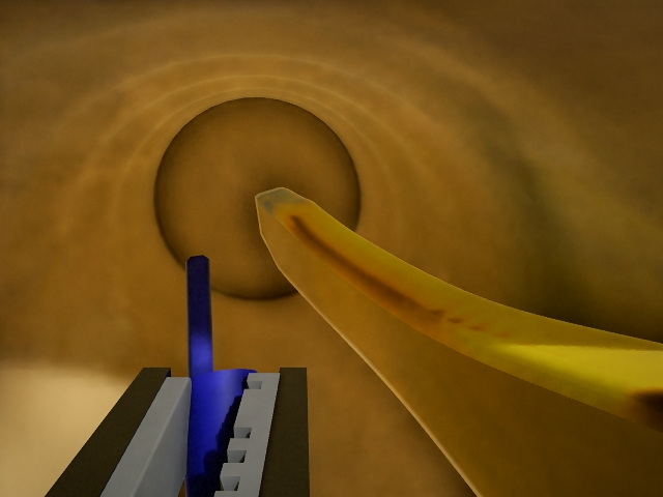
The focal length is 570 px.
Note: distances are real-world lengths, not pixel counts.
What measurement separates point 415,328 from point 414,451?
4.0cm

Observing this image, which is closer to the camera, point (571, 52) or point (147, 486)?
point (571, 52)

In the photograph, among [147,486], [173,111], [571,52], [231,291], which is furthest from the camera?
[231,291]

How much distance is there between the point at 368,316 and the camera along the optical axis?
0.291 feet

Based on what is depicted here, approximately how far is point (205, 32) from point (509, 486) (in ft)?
0.187

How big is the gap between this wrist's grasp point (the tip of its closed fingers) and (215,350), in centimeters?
6.5

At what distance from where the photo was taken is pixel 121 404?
0.217 feet

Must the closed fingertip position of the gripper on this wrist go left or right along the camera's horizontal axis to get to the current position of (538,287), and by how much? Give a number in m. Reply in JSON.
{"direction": "right", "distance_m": 0.043}

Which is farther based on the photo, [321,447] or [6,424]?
[321,447]

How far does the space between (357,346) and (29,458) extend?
2.08 inches

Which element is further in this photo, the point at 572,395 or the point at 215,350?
the point at 215,350

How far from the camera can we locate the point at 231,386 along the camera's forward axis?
0.073 m

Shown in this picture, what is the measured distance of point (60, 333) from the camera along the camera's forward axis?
0.309 feet

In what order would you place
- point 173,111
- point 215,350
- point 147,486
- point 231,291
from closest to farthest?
point 147,486
point 173,111
point 215,350
point 231,291

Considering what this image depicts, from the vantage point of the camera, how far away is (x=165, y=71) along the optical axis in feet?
0.241

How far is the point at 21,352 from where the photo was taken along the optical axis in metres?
0.084

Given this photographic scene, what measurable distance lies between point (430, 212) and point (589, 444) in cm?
6.9

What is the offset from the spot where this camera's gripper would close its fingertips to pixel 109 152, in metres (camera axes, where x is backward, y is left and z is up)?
(-0.025, 0.025, 0.039)

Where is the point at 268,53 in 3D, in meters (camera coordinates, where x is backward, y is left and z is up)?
(-0.064, 0.007, 0.022)

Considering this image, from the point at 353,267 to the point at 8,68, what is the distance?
0.058m

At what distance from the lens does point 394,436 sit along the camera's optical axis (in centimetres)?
10.7

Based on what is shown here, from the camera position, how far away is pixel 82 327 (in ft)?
0.337

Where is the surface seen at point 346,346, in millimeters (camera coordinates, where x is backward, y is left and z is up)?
(-135, -4, -23)

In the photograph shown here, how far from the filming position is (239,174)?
15.6 centimetres

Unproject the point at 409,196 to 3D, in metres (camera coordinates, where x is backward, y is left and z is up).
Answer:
(-0.119, -0.016, 0.011)

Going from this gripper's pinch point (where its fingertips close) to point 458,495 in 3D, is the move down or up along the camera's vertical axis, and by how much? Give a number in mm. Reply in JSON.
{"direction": "down", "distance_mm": 17}

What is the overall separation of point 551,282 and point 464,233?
0.081 feet
